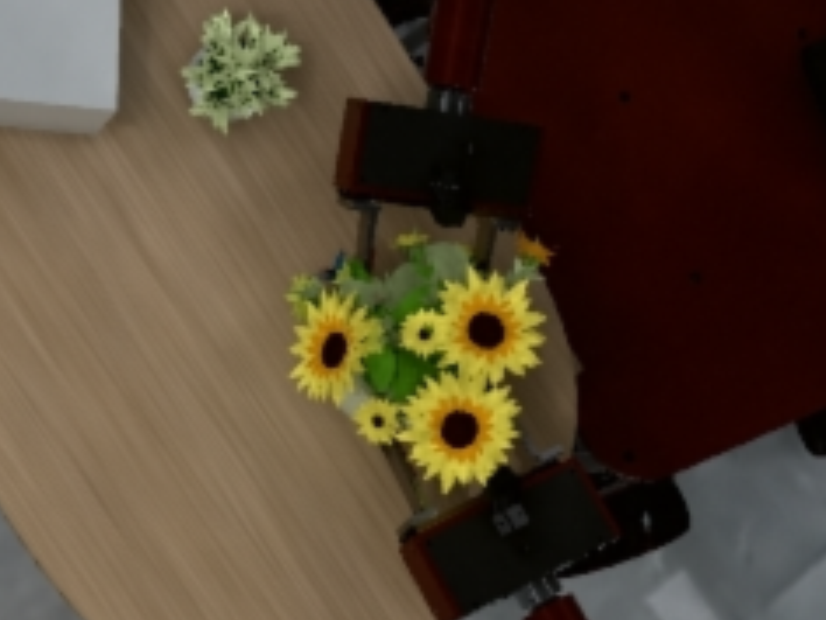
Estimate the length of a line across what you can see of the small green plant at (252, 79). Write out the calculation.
Real size ~ 8.3 cm
Opposite edges: (200, 50), (286, 98)
Size in pixels = sqrt((286 - 200)**2 + (98 - 50)**2) = 98 px
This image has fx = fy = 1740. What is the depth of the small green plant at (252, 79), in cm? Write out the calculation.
Depth = focal length * real size / size in pixels = 1740 * 8.3 / 98 = 147.4 cm
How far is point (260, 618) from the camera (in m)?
1.43
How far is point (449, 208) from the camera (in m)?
1.37
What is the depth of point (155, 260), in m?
1.45
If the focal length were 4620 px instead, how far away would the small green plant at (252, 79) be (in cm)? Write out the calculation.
Depth = focal length * real size / size in pixels = 4620 * 8.3 / 98 = 391.3 cm
